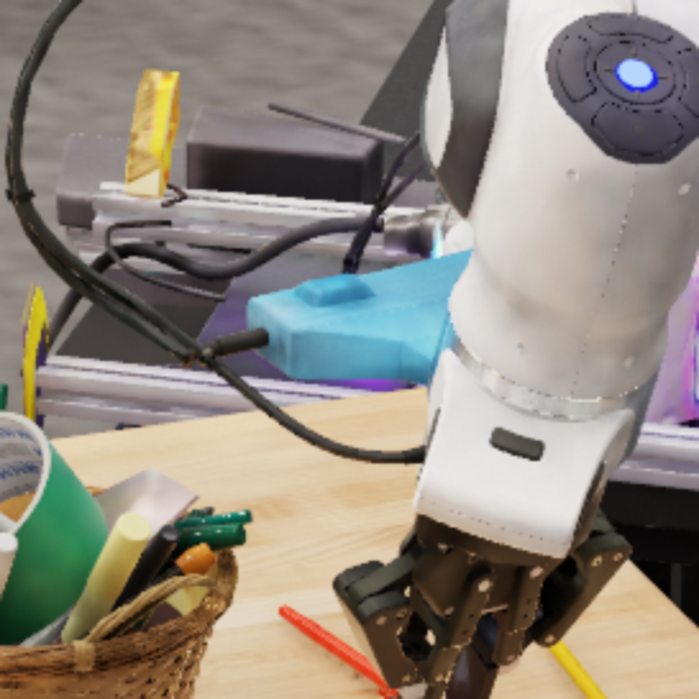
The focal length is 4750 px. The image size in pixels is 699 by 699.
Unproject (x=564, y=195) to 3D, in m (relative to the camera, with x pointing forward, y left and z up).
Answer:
(1.790, -0.081, 0.058)

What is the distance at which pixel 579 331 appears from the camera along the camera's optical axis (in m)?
1.83

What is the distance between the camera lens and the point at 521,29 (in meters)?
1.85

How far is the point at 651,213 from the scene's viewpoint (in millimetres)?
1792

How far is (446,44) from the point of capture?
6.151 feet

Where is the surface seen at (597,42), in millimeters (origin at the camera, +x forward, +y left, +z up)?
(1802, -94, 116)

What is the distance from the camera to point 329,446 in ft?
6.20

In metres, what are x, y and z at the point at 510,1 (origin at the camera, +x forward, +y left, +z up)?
(1.872, -0.063, 0.137)

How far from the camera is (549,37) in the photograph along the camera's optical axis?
5.928 feet

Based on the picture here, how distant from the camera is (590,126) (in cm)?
178.0

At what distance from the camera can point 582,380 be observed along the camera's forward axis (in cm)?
184.3

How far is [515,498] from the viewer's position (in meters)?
1.83
